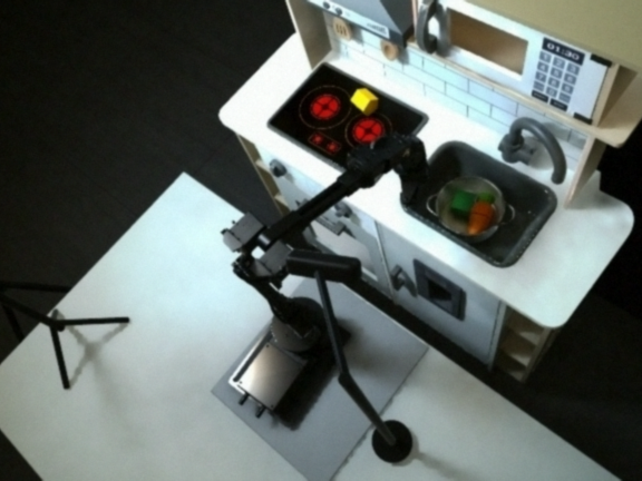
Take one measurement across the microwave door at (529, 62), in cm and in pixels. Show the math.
Actual size ≈ 25.4 cm
Opposite edges: (418, 15), (600, 93)
Size in pixels = √((600 − 418)² + (93 − 15)²) = 198 px
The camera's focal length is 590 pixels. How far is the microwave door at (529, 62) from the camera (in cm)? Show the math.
Depth = focal length × actual size / size in pixels = 590 × 25.4 / 198 = 75.7 cm
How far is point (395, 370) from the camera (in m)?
1.065
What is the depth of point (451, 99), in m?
1.118
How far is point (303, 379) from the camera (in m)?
1.071
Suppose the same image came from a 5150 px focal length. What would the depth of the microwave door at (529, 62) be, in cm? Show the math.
Depth = focal length × actual size / size in pixels = 5150 × 25.4 / 198 = 660.7 cm
